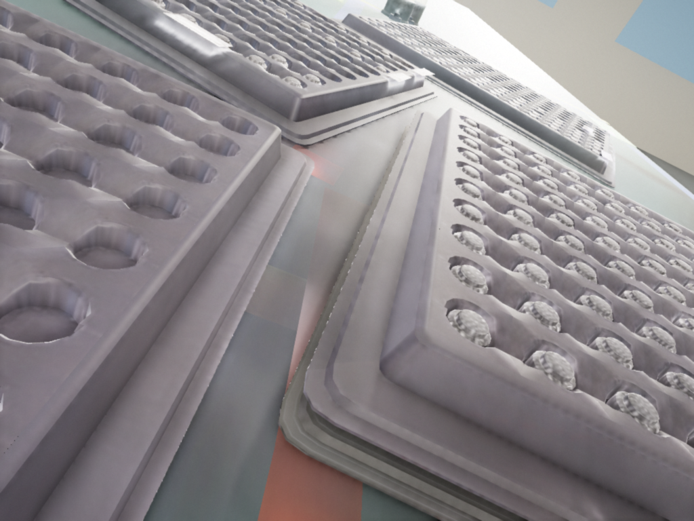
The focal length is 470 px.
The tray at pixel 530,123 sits 38.2 cm from the camera.
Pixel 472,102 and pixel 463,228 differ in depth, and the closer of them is pixel 463,228.
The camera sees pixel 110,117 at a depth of 11.7 cm.
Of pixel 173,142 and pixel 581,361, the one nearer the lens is pixel 581,361.
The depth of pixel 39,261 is 7.5 cm.
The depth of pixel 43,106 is 11.6 cm.
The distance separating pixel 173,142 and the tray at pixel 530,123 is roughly 33.5 cm.
